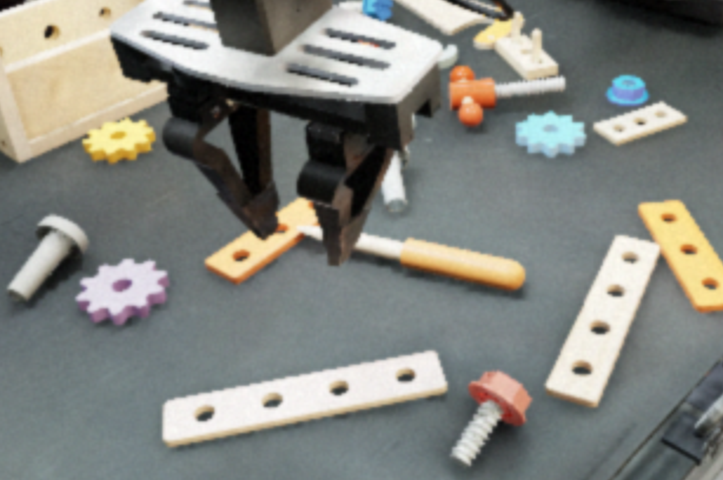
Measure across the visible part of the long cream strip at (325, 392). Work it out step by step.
True size: about 15.2 cm
Edge pixels: (162, 425), (442, 370)
Size in pixels = sqrt((442 - 162)^2 + (425 - 370)^2) = 285 px
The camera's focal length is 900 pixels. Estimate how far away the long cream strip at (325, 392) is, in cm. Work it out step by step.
Distance = focal length * true size / size in pixels = 900 * 15.2 / 285 = 48.0 cm
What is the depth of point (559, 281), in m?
0.568
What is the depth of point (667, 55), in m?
0.827
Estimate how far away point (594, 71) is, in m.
0.804
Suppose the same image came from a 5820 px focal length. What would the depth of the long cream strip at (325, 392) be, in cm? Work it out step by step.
Distance = focal length * true size / size in pixels = 5820 * 15.2 / 285 = 310.4 cm
